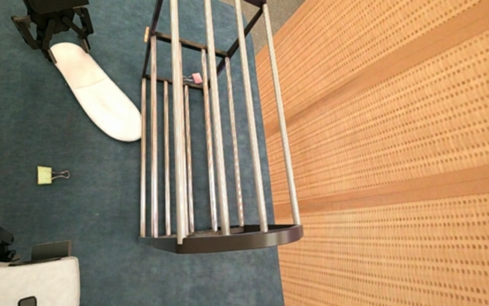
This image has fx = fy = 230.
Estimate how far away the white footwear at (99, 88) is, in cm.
59.0
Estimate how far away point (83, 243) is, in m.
0.488
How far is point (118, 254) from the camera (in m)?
0.513
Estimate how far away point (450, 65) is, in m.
0.606
